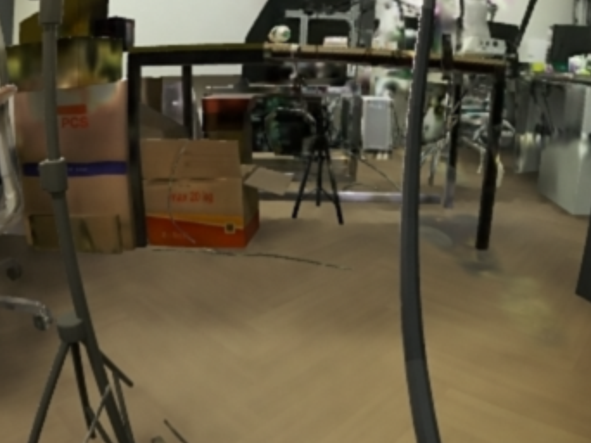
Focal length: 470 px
Tell me the distance from the camera to the point at x=57, y=192. Give it in inches. Leave out the unit.
Answer:
22.7
Of the point at x=296, y=405 and the point at x=465, y=353, which has the smaller depth?
Answer:
point at x=296, y=405
How far away does the point at x=301, y=428 sit from the point where this was shot in inches? Leave out the unit.
Answer:
36.8
Does the camera see the point at x=389, y=438 at a greater distance than the point at x=553, y=307? Write 1 for yes and 0 for no.
Answer:
0
What distance separates the point at x=301, y=428 from the point at x=296, y=405 in inches? Leave out the unit.
Answer:
3.0
So how far away from us is the point at x=218, y=417 in this picture in inches? Leave out the unit.
Answer:
38.1
